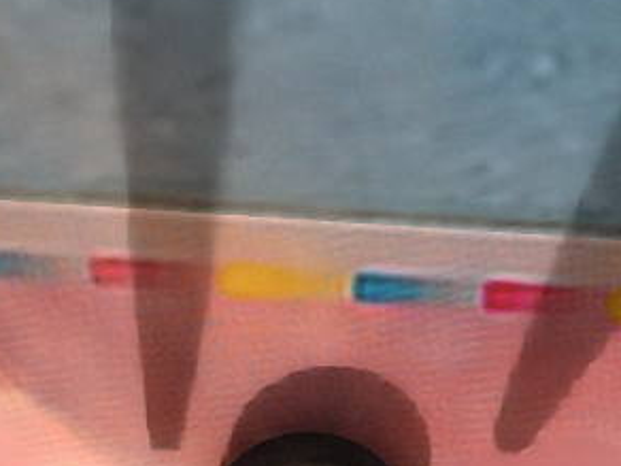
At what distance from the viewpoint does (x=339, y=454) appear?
0.110m

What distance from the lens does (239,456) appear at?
11.5 centimetres

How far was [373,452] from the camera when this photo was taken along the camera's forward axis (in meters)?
0.116

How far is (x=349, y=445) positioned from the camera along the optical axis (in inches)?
4.45
